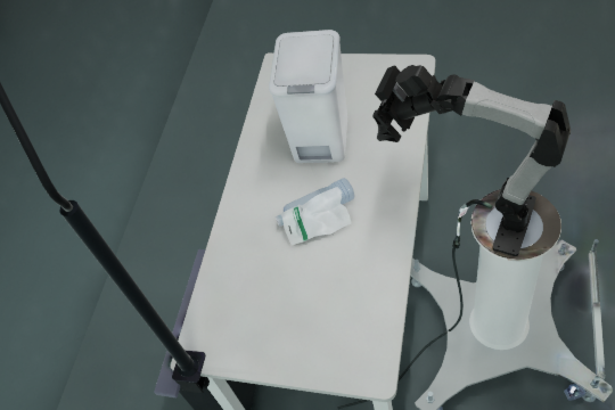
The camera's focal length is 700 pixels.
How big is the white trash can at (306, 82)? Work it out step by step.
Real size: about 40.2 cm
Endpoints: (301, 31), (314, 162)
Apparent size = sqrt((314 - 301)^2 + (162 - 31)^2) = 132 px
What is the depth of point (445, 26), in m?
3.483
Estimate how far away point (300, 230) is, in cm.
201.3
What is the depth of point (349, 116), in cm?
226.4
